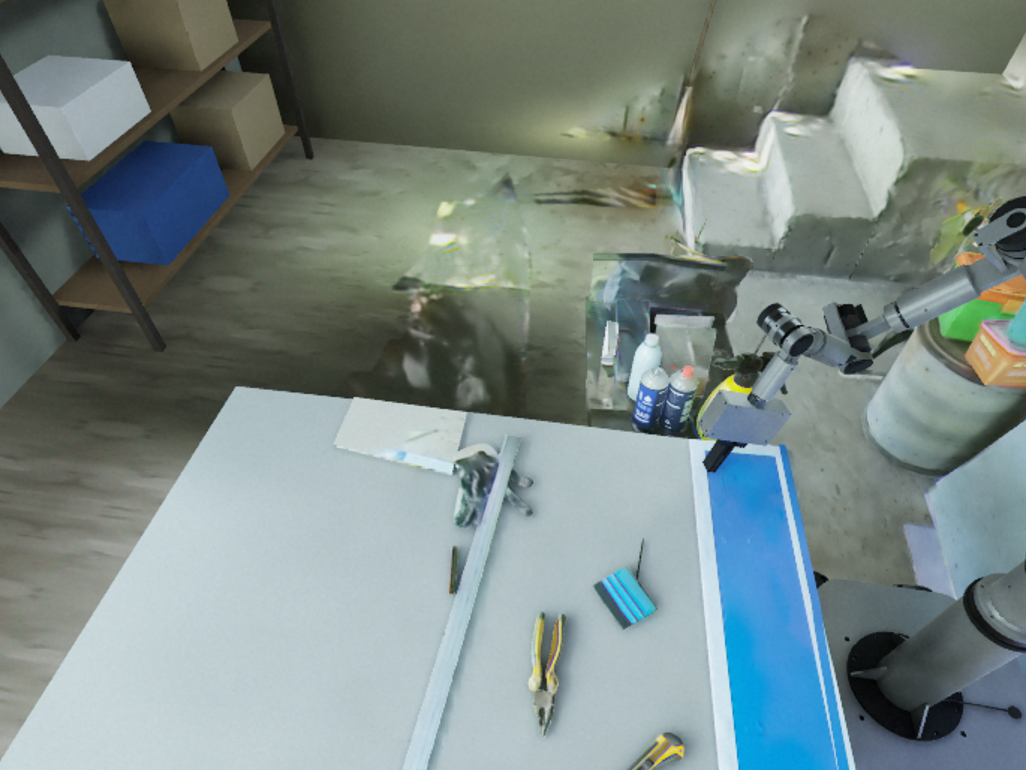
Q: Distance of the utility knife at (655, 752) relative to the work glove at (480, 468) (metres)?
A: It's about 0.60 meters.
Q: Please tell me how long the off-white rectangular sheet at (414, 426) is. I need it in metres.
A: Best guess, 0.26 meters.
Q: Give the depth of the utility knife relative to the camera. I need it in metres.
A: 0.90 meters or so.
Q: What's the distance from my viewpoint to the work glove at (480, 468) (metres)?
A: Somewhere near 1.22 meters.
